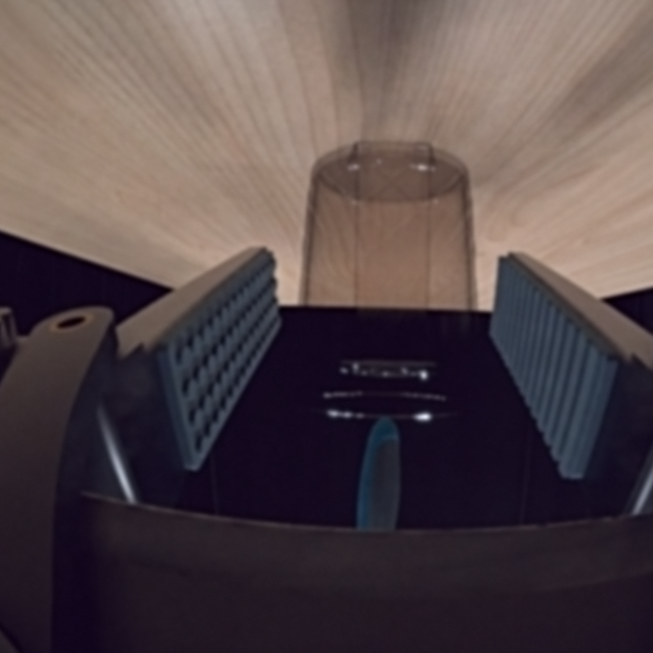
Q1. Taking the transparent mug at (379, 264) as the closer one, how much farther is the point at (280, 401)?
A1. 1761mm

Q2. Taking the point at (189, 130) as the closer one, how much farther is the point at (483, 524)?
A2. 1550mm

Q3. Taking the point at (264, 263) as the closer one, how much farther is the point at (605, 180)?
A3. 52mm

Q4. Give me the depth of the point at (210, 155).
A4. 166mm

